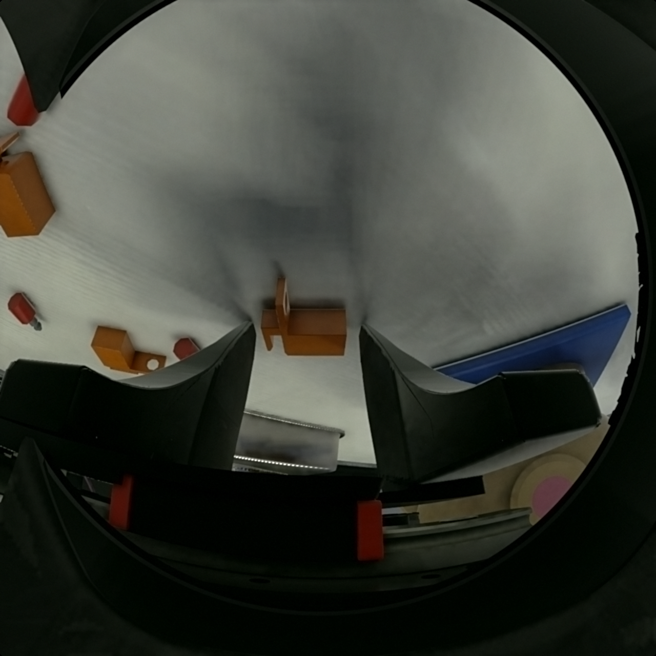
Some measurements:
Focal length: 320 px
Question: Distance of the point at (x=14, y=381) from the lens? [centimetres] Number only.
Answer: 3

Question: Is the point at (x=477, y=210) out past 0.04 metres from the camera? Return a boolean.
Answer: True

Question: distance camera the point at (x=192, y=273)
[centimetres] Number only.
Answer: 12

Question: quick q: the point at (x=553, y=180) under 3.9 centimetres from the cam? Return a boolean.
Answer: False

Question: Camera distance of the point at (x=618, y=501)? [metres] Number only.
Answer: 0.01

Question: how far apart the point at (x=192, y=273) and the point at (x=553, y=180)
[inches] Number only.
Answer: 6

